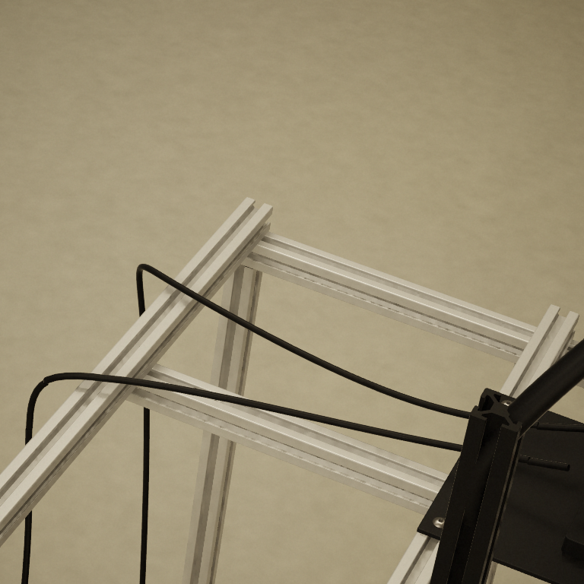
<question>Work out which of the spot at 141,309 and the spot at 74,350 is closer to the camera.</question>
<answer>The spot at 141,309.</answer>
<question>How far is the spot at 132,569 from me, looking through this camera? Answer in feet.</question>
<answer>6.7 ft.</answer>
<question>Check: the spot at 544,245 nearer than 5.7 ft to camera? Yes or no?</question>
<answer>No.</answer>
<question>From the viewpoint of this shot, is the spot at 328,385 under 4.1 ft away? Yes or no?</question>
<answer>No.</answer>
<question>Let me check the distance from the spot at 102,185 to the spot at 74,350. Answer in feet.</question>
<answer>1.1 ft.</answer>
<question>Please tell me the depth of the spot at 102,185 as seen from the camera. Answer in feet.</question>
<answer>8.5 ft.</answer>
